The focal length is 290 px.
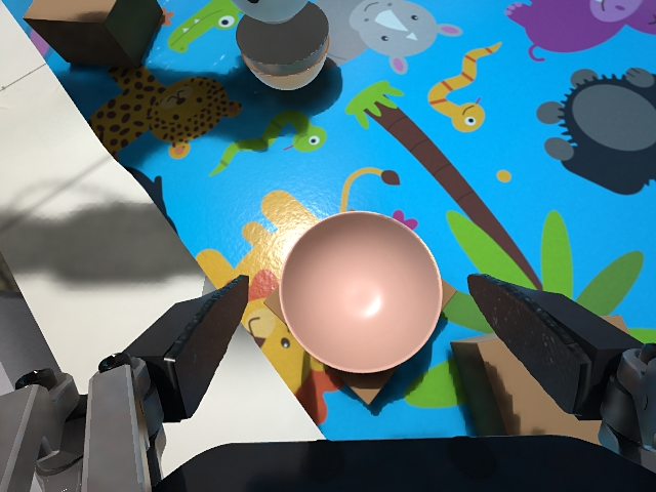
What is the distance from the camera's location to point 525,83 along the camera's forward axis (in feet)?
0.874

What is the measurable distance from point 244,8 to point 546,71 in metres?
0.272

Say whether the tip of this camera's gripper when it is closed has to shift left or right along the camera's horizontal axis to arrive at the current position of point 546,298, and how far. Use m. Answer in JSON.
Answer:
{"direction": "right", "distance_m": 0.051}

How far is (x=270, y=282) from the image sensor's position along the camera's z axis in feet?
0.734

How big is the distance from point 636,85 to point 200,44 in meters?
0.420

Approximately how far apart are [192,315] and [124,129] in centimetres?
28.1

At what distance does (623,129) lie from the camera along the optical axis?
0.809ft

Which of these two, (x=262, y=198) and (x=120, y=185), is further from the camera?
(x=120, y=185)

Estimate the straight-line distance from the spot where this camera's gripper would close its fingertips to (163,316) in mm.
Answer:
79

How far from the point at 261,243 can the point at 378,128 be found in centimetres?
14.6

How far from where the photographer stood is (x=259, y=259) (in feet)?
0.753

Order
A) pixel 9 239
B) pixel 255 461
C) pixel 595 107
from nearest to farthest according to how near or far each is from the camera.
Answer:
pixel 255 461 → pixel 595 107 → pixel 9 239

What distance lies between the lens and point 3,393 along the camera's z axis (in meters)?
0.396

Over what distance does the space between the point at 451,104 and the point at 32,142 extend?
0.753 metres

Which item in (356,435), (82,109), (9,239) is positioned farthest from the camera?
(9,239)

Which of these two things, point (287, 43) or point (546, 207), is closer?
point (546, 207)

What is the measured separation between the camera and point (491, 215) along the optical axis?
22.9 cm

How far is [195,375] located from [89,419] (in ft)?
0.119

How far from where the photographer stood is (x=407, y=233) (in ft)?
0.487

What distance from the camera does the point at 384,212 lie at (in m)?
0.235

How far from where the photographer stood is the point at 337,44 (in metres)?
0.293

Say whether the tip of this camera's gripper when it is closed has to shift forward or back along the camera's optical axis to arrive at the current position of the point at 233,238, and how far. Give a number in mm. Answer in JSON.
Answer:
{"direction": "forward", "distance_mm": 103}

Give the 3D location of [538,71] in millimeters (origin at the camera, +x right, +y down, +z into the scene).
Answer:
(197, -164, 270)

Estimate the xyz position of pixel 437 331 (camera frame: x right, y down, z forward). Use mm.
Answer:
(78, 61, 205)

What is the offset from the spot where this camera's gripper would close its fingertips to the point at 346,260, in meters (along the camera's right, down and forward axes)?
(-0.001, -0.004, 0.039)

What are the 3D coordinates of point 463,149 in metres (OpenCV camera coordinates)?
(0.117, -0.084, 0.249)
